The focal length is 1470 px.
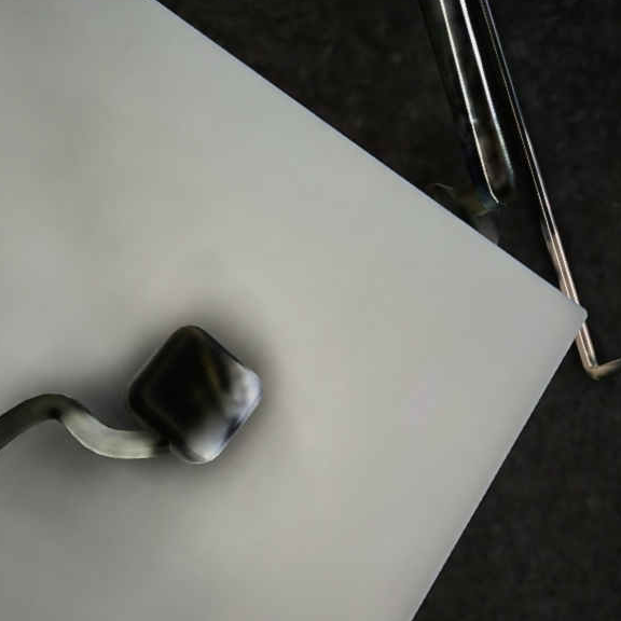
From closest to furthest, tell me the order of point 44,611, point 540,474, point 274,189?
point 44,611
point 274,189
point 540,474

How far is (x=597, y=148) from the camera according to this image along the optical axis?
45.39 inches

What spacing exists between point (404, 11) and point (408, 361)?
86.8 cm

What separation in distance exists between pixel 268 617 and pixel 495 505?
0.834 metres

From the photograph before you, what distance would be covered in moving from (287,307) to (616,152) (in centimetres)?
91.3

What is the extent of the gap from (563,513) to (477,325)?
2.755 feet

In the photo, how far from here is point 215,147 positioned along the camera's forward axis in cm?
28.6

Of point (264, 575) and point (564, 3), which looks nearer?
point (264, 575)

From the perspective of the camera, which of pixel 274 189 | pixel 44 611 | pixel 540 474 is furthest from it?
pixel 540 474

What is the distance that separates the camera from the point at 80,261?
10.88 inches

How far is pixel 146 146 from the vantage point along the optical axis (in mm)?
283

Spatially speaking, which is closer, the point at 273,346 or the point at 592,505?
the point at 273,346

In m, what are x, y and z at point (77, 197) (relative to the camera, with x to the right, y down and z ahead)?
(-0.044, -0.021, 0.278)

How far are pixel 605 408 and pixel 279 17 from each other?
0.387 meters

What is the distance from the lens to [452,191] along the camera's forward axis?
1.053 metres

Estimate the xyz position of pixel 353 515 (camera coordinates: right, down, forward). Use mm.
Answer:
(8, 40, 283)

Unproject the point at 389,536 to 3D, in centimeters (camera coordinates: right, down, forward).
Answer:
(1.5, 4.4, 28.5)

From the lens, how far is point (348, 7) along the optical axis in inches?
43.77

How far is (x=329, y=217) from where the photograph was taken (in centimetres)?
29.1

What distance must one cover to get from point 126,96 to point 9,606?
0.322 feet

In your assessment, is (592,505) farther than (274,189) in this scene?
Yes

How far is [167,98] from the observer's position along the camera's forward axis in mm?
285

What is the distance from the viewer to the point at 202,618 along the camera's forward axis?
27.3 centimetres
